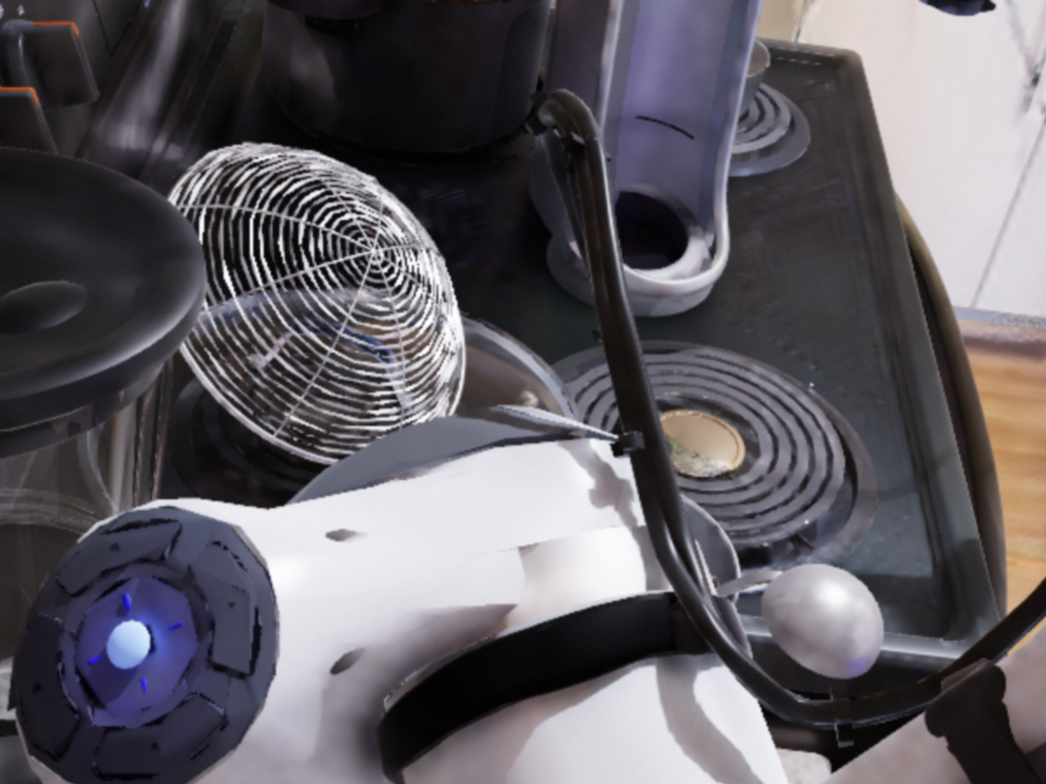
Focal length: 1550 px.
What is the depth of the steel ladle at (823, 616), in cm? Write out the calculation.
Actual span ≈ 6.2 cm
Edges: (769, 570), (874, 661)
Span in pixels = √((874 − 769)² + (661 − 570)²) = 139 px
Depth = focal length × actual span / span in pixels = 1550 × 6.2 / 139 = 69.1 cm
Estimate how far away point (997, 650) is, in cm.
35.8
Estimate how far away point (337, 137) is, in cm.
120.4
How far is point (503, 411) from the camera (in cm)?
41.9
